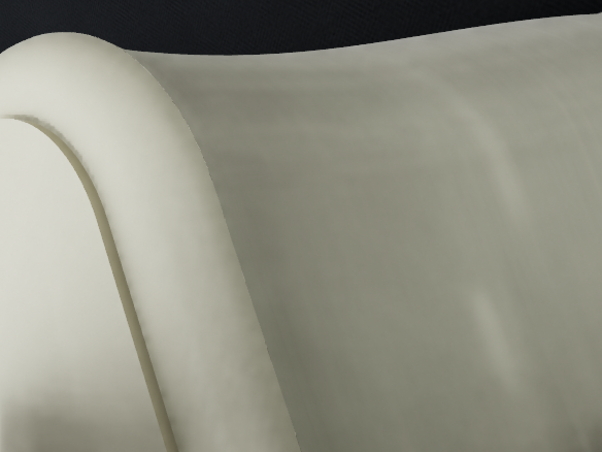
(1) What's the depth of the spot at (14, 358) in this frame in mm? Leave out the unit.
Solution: 120
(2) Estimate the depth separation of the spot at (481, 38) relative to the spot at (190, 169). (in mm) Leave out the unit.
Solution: 67
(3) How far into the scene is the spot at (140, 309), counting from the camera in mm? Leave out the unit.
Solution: 103
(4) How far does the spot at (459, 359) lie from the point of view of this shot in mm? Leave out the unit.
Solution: 118
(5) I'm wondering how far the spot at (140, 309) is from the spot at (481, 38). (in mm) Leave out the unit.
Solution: 93
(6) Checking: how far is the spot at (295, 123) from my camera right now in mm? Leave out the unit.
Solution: 116
